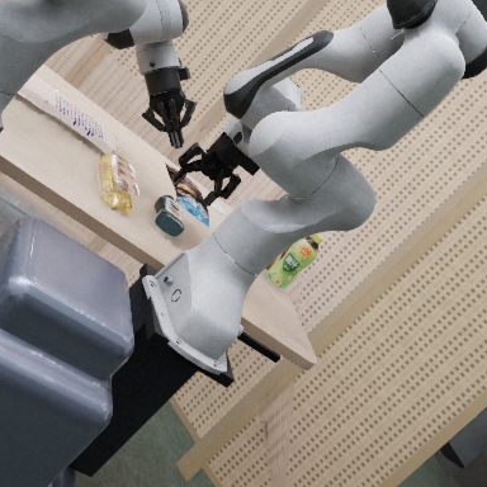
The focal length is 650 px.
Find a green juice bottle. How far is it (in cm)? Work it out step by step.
Location: (303, 255)
Edges: (272, 282), (314, 241)
Size in pixels = sqrt((314 - 272)**2 + (282 - 241)**2) = 59 px
Actual size ~ 15.7 cm
Distance = focal length * actual size / size in pixels = 650 * 15.7 / 59 = 173.0 cm
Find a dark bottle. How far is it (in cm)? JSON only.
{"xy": [173, 225], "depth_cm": 140.3}
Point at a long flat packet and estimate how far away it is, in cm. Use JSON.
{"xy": [48, 103], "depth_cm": 143.0}
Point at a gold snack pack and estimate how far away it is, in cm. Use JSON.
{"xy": [121, 197], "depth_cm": 129.6}
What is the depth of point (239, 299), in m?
1.079
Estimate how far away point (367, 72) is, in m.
1.179
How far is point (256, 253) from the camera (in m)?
1.069
